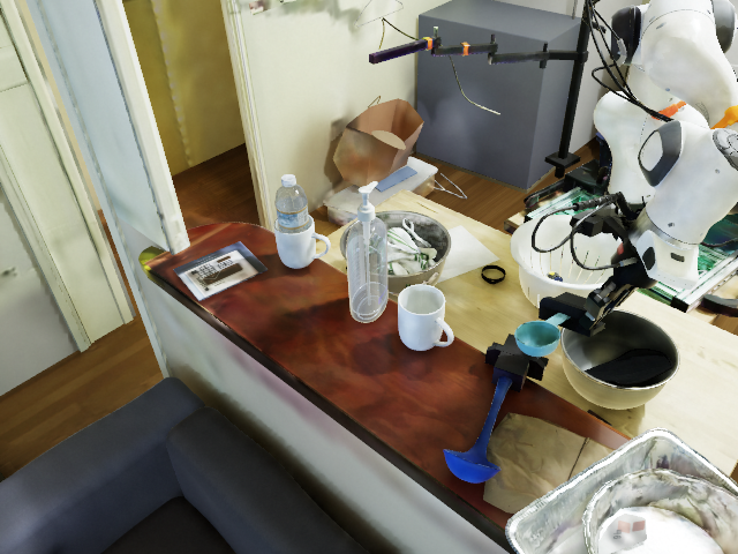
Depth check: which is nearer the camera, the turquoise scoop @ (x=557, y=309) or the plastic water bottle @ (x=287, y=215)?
The turquoise scoop
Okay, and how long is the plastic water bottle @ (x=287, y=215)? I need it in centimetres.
9.6 cm
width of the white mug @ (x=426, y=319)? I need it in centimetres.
8.4 cm
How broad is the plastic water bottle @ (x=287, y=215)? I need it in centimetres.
6.2 cm
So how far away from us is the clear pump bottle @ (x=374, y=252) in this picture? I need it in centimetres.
107.4 cm
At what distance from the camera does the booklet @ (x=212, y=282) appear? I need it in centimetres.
128.2 cm
